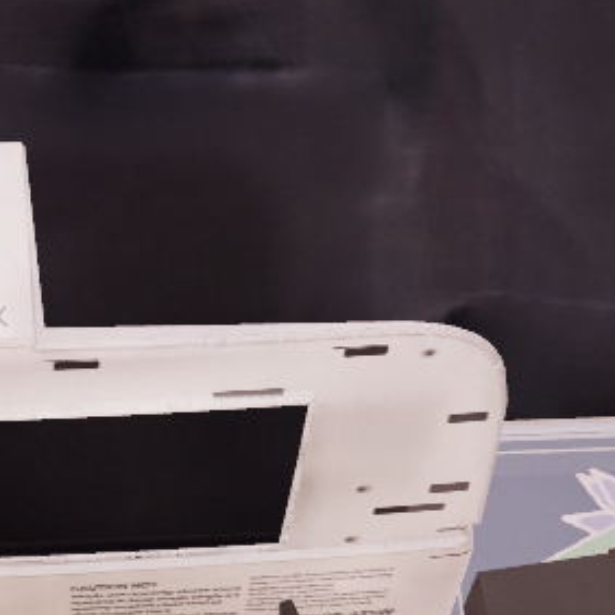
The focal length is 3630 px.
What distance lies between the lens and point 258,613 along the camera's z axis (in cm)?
108.7

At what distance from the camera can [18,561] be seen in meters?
1.043

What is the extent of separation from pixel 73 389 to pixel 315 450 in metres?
0.078

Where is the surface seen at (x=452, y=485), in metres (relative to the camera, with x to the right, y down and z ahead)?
(0.042, 0.051, 1.041)

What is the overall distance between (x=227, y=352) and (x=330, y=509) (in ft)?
0.302

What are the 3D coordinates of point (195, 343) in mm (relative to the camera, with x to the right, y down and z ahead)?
(-30, 10, 963)

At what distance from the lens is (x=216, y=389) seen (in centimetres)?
98.2

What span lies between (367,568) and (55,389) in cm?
14.1

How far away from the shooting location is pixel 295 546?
105.9 centimetres

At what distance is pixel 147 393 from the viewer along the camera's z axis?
980mm

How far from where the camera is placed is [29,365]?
962 millimetres

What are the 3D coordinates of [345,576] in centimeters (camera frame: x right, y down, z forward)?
(1.1, 8.0, 107.4)

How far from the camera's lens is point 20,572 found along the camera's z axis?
3.448 feet

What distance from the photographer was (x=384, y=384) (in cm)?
99.1

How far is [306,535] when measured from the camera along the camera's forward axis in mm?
1054
